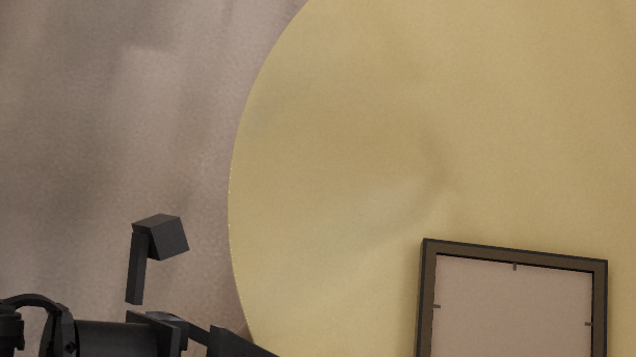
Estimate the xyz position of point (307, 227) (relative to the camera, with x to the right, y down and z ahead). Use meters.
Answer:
(-0.009, 0.040, 1.252)

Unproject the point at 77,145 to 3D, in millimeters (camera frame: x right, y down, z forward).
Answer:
(-319, -43, 2028)

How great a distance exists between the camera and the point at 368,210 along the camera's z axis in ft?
4.148

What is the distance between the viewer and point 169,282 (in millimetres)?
1970

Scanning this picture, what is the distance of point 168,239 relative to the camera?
102.8cm

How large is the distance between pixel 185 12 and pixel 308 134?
0.876 metres

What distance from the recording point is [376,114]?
1298 mm

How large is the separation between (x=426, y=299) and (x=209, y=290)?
2.570 ft

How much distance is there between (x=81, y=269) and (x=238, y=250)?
2.513 ft

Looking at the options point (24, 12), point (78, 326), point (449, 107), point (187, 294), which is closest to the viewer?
point (78, 326)

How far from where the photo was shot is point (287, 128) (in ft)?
4.214

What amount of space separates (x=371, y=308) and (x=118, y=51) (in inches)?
37.52

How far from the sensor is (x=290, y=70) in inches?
51.39

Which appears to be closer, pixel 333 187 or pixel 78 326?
pixel 78 326

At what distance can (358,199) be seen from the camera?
1267mm

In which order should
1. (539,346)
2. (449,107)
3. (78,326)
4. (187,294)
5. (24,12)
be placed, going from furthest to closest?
(24,12) → (187,294) → (449,107) → (539,346) → (78,326)

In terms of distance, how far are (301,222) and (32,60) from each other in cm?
91.6

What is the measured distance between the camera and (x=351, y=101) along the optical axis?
130.1cm

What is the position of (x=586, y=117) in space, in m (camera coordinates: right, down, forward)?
(0.232, -0.053, 1.319)

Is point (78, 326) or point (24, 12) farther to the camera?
point (24, 12)

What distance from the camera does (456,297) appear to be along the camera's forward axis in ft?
4.038

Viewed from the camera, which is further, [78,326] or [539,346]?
[539,346]

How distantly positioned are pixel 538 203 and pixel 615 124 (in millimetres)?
106
